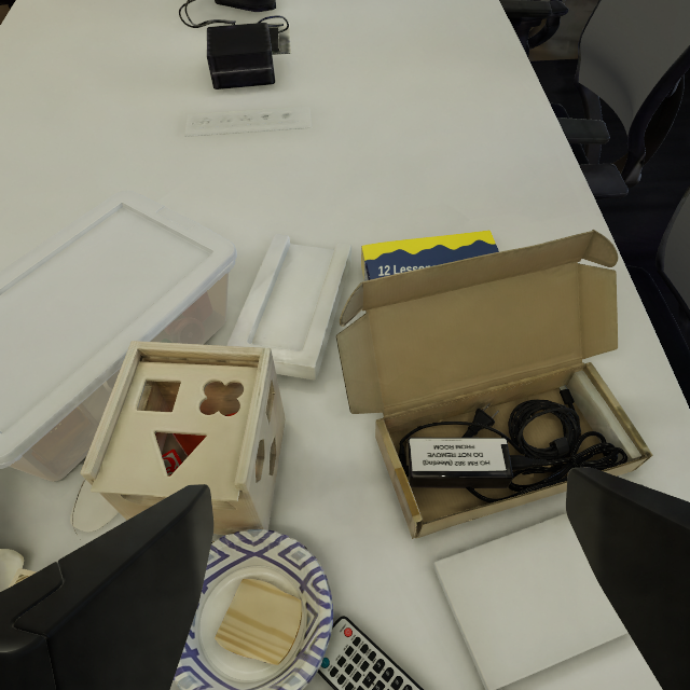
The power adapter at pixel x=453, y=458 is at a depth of 57 cm.
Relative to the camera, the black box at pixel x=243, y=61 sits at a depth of 104 cm.
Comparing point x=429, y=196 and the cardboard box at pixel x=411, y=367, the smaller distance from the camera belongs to the cardboard box at pixel x=411, y=367.
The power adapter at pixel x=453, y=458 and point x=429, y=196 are 47 cm apart.
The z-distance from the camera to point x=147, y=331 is 56 cm.
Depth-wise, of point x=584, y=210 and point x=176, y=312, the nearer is point x=176, y=312.
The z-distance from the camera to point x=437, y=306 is 57 cm.
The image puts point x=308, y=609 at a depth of 50 cm.
